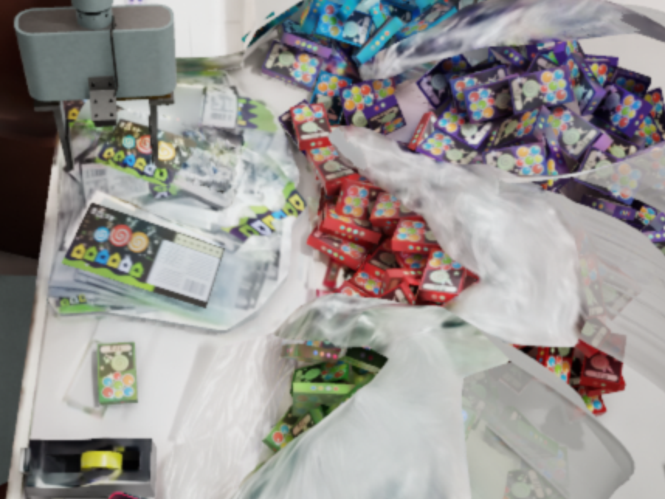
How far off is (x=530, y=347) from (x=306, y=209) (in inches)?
13.89

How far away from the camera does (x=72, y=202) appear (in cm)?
130.9

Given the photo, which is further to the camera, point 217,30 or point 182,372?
point 217,30

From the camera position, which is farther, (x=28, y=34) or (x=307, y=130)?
(x=307, y=130)

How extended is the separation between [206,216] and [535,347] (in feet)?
1.478

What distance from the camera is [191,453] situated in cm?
121.6

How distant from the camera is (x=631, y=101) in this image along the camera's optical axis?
1.298 m

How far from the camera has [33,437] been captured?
1.207 metres

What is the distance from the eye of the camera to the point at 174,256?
4.210ft

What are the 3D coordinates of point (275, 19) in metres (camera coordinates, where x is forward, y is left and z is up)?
(1.362, 0.077, 0.304)

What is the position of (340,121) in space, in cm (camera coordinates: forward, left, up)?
(143.9, -1.0, 17.9)

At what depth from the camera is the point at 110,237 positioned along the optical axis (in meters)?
1.287

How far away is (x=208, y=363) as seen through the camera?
4.173 feet

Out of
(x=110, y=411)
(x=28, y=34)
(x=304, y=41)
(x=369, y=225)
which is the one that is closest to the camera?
(x=28, y=34)

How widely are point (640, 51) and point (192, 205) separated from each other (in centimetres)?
72.4

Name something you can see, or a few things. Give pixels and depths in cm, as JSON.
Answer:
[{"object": "purple candy box", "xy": [611, 107], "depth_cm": 131.7}, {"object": "black tape dispenser", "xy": [50, 464], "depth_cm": 116.1}, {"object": "pouch", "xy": [135, 245], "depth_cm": 128.5}, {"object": "green candy box", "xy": [126, 391], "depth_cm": 122.8}]

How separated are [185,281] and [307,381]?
205mm

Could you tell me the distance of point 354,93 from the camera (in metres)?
1.392
